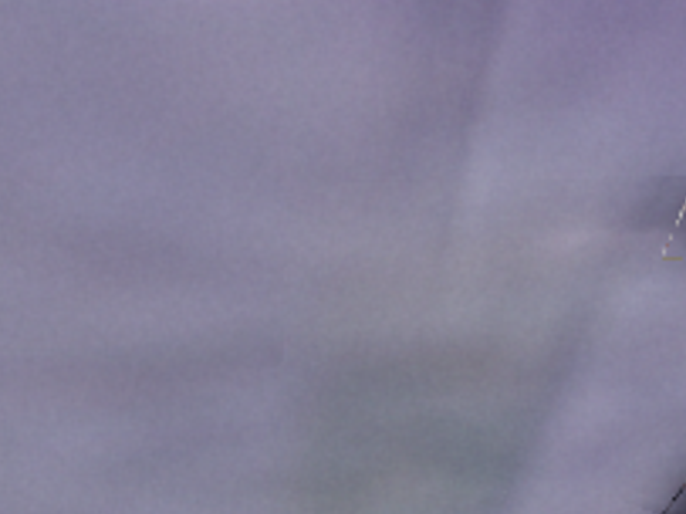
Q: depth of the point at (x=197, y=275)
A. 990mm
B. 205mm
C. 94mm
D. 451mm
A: A
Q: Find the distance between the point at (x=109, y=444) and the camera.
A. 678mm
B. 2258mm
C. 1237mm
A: C
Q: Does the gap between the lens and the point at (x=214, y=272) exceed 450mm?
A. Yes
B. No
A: A
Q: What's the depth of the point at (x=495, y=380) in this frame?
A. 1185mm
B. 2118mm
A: A
